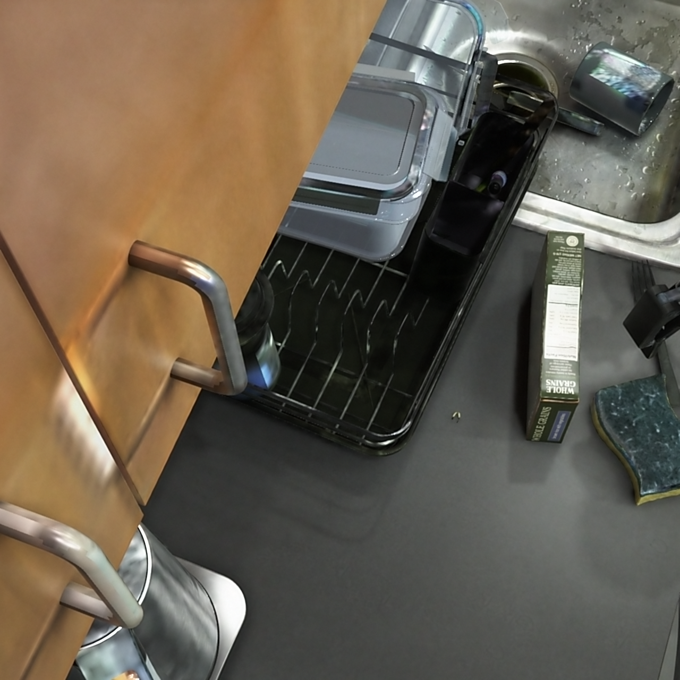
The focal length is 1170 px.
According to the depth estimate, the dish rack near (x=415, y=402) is 97.7 cm from the camera.
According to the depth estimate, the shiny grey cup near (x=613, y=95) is 135.3 cm from the camera.
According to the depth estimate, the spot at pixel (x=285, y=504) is 106.9 cm from the camera.
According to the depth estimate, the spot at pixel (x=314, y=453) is 109.2 cm from the camera.
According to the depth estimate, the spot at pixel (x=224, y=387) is 50.4 cm from the camera.
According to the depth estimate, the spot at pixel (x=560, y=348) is 102.7 cm from the camera.
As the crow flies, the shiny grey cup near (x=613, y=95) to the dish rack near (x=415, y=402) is 56.4 cm.
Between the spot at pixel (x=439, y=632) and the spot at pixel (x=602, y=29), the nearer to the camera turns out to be the spot at pixel (x=439, y=632).
